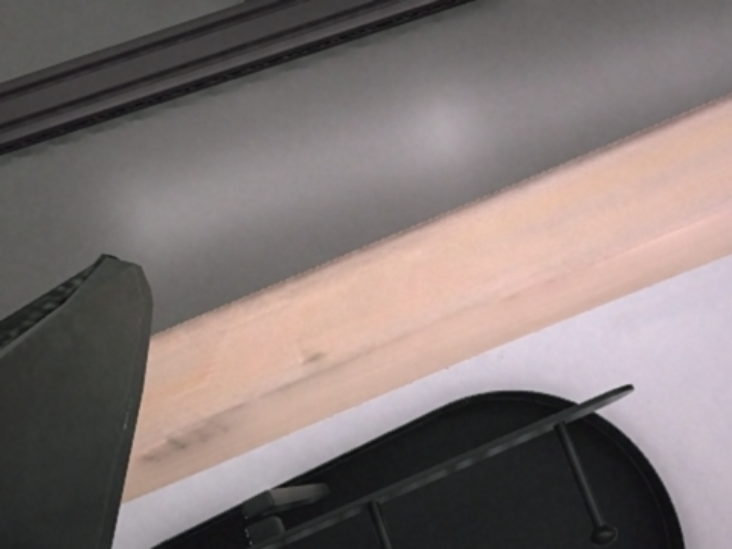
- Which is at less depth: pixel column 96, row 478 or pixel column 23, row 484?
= pixel column 23, row 484
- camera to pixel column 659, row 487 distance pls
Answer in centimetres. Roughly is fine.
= 47
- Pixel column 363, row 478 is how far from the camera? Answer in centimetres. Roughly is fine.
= 50
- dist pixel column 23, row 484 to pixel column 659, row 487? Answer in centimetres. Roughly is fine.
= 41
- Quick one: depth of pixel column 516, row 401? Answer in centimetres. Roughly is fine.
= 50
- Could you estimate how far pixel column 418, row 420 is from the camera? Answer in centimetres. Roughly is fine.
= 48
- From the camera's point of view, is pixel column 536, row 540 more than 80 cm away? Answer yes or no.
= No
